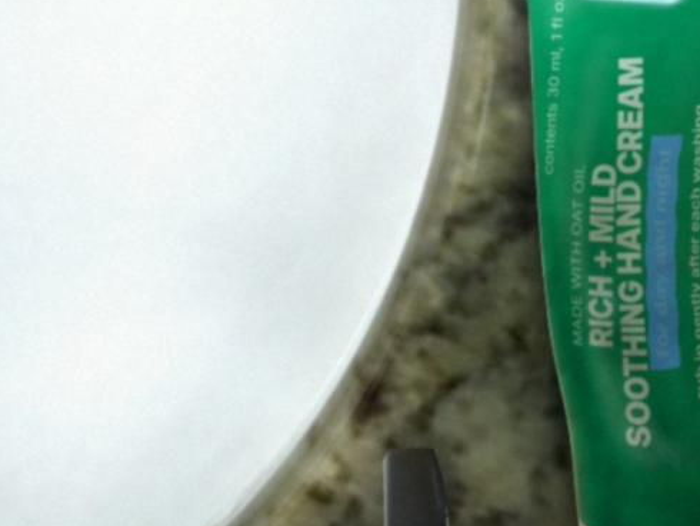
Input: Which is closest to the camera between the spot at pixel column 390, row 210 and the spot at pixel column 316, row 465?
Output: The spot at pixel column 316, row 465
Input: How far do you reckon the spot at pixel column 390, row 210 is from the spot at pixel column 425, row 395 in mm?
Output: 58 millimetres
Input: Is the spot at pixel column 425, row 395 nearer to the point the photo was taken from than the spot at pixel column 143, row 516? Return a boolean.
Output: True
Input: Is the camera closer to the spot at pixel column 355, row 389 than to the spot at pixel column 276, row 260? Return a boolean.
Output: True
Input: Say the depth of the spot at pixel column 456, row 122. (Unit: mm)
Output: 166 millimetres
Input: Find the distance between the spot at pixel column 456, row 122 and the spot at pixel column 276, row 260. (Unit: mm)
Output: 93 millimetres
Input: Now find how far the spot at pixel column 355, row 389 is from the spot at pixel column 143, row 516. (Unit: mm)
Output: 82 millimetres
